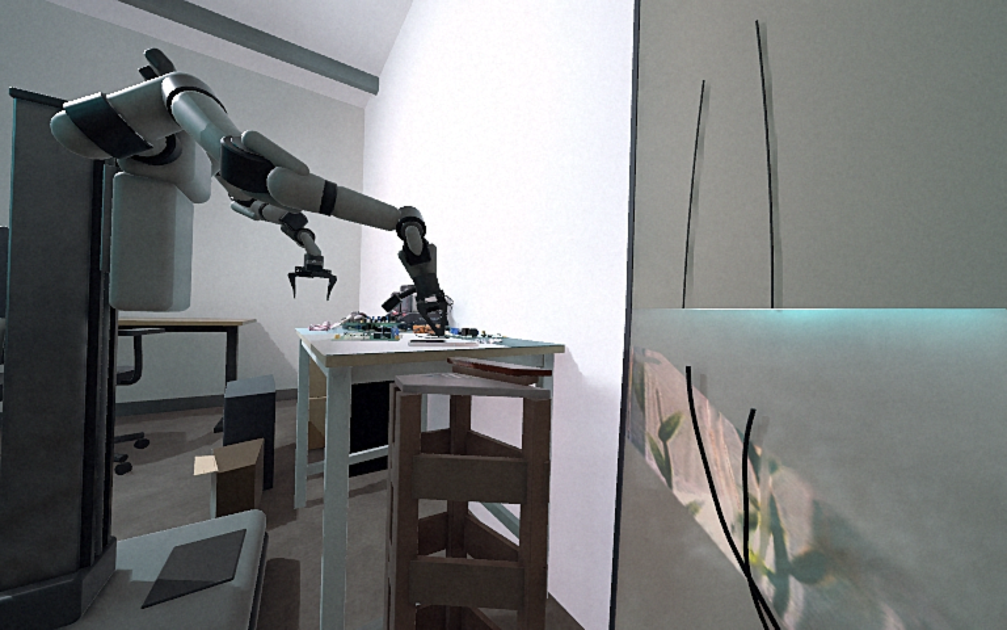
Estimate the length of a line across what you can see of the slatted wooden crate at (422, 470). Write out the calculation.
True size ≈ 29.0 cm
Opposite edges: (386, 496), (549, 501)
Apparent size = √((549 − 386)² + (501 − 496)²) = 163 px
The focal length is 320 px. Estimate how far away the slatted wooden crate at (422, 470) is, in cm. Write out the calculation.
Distance = focal length × true size ÷ apparent size = 320 × 29.0 ÷ 163 = 56.9 cm
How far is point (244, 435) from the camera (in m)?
1.389
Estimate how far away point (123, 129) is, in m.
0.582
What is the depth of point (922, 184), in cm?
37.2
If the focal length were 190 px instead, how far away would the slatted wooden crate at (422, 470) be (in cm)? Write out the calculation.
Distance = focal length × true size ÷ apparent size = 190 × 29.0 ÷ 163 = 33.8 cm
